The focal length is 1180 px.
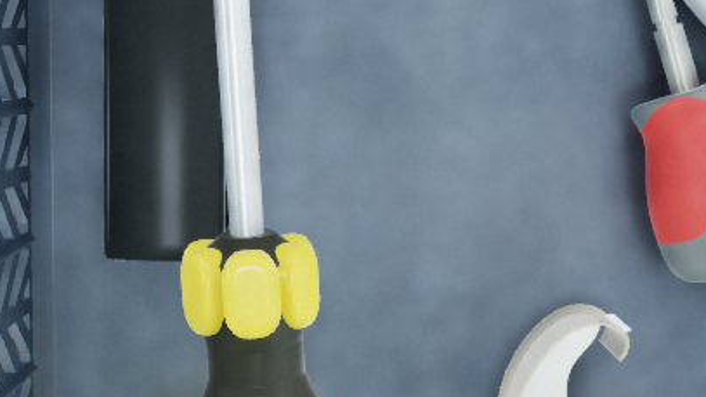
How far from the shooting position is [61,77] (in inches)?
11.72

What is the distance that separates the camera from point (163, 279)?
12.03 inches

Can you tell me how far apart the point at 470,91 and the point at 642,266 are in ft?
0.214

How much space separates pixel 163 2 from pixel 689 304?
6.30 inches

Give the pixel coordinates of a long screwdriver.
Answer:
(259, 285)

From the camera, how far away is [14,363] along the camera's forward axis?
0.291 meters

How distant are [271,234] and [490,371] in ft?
0.627

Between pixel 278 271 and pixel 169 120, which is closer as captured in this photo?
pixel 278 271

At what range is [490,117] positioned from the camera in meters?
0.304

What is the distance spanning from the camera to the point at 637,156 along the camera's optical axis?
30.7 centimetres

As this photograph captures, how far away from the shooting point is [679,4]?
30.3 centimetres

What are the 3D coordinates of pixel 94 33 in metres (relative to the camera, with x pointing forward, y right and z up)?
(0.297, -0.065, 0.041)

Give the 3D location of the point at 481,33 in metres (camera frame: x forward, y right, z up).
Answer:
(0.301, 0.033, 0.042)

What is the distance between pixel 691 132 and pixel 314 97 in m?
0.093

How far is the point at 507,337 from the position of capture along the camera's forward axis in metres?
0.312

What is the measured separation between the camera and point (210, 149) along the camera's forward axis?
25.4 cm

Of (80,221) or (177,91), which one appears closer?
(177,91)

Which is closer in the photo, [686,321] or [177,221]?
[177,221]
